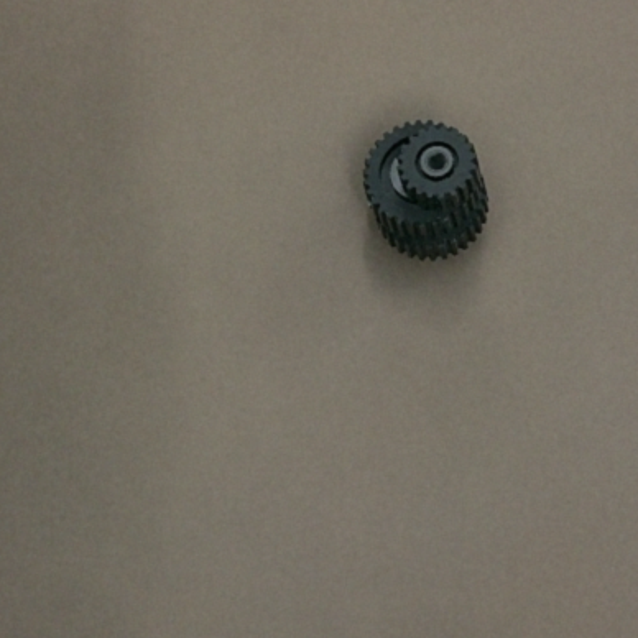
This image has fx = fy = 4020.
From the lens, the point at x=433, y=482 is about 111 centimetres away.
The Euclidean distance from the point at x=433, y=482 to the small black gear at x=420, y=166 measures 9 centimetres.
The depth of the small black gear at x=420, y=166 is 112 centimetres.
Seen from the camera, the point at x=397, y=186 lies at a depth of 112 centimetres.
The Euclidean distance from the point at x=397, y=186 to the point at x=369, y=43 measures 6 centimetres.
From the point at x=275, y=180 to the point at x=157, y=41 it is 6 centimetres.
Seen from the camera, the point at x=157, y=41 lies at a depth of 118 centimetres.
